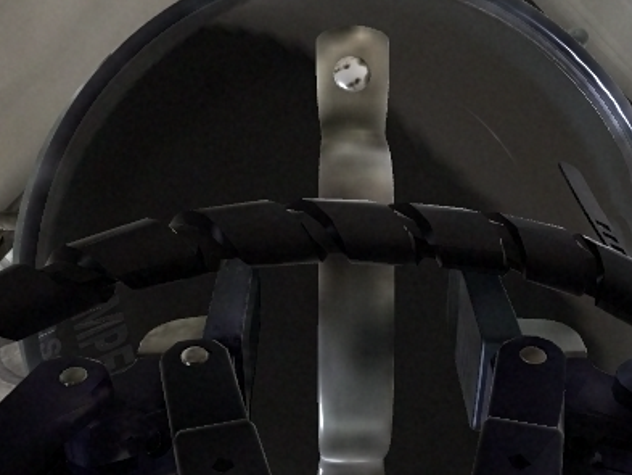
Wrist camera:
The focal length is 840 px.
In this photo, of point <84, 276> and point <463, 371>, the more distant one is point <463, 371>.
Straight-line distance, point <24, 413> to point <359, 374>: 67 millimeters.
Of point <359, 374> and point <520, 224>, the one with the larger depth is point <359, 374>.
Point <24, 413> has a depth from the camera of 127 millimeters.
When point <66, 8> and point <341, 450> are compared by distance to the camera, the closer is point <341, 450>.
